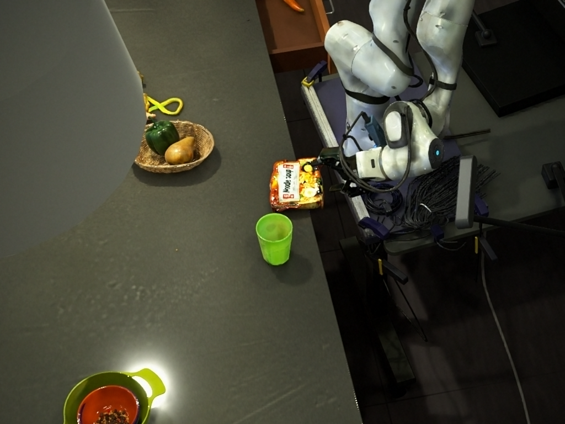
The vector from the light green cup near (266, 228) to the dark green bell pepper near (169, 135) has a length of 1.3 ft.
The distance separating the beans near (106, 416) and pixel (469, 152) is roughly 4.1 ft.
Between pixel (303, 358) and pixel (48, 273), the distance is 2.2 ft.
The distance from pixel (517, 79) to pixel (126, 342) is 4.4 ft.
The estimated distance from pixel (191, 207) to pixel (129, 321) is 1.2 ft.
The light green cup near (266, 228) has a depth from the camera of 10.5 ft.
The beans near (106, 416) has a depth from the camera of 9.6 ft.
